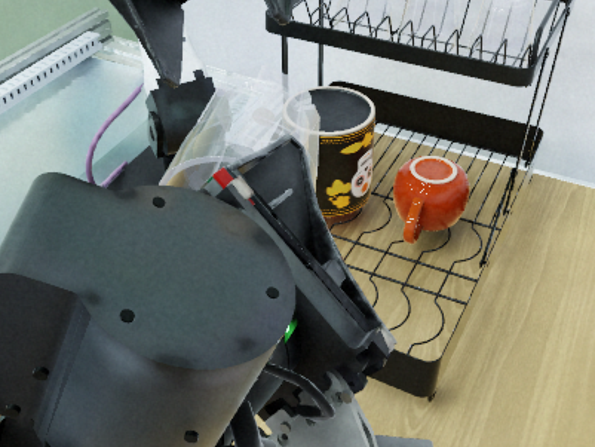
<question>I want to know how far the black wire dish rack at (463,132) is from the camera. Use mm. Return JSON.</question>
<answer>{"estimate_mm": 921}</answer>
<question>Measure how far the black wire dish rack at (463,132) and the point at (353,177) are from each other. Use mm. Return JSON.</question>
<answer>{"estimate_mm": 217}</answer>
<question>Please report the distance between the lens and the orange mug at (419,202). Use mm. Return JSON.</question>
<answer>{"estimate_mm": 760}</answer>
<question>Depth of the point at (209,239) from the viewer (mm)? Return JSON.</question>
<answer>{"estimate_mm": 173}</answer>
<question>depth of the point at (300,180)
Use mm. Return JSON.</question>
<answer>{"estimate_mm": 341}</answer>
